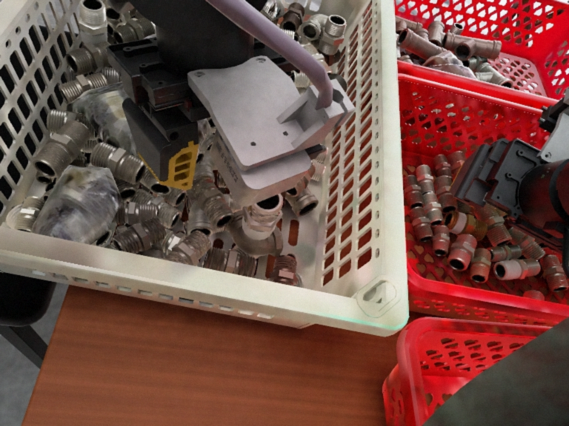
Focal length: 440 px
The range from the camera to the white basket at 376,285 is 0.289m.
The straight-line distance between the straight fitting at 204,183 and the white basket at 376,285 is 0.158m.
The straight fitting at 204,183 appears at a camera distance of 0.353m.
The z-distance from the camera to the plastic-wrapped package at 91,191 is 0.316m.
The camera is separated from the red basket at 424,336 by 0.313m.
